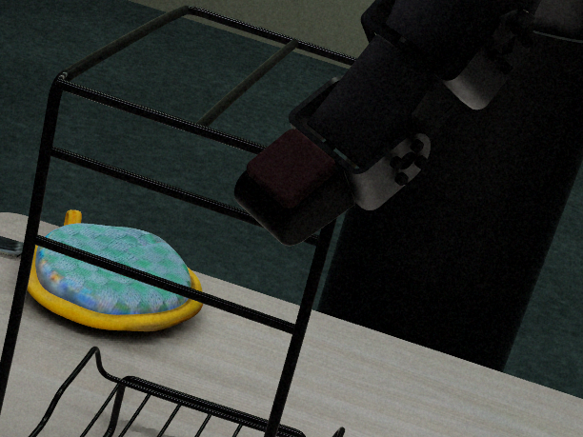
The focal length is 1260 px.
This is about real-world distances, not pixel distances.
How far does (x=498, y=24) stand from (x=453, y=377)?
53.6 cm

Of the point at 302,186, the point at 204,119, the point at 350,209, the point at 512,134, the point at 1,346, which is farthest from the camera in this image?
the point at 350,209

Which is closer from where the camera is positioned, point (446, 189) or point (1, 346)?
point (1, 346)

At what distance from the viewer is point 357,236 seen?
101.6cm

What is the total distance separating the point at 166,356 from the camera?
2.632ft

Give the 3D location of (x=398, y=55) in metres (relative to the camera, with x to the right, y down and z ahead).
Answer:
(0.032, -0.049, 0.381)

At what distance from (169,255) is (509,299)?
0.30 m

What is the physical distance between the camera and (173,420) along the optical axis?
0.74 meters

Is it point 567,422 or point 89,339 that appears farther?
point 567,422

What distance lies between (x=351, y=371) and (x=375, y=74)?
48.4 centimetres

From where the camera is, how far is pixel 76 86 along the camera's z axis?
43.6 centimetres

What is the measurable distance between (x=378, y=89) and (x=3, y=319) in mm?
473

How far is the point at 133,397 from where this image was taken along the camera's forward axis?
752 mm

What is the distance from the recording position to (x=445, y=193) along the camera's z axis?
0.95 m

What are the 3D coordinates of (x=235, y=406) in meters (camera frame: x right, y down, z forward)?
(-0.034, 0.114, 0.771)

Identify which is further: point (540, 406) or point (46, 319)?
point (540, 406)

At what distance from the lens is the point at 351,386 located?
0.83 metres

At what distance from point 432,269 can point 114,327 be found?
28.7cm

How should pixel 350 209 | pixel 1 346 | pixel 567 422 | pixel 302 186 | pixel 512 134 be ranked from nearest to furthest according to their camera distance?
pixel 302 186
pixel 1 346
pixel 567 422
pixel 512 134
pixel 350 209

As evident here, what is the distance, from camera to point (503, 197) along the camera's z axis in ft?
3.12

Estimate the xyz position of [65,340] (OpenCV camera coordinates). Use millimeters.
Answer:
(-141, 76, 789)

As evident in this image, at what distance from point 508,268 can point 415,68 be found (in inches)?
24.72

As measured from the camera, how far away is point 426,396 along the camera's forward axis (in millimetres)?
840
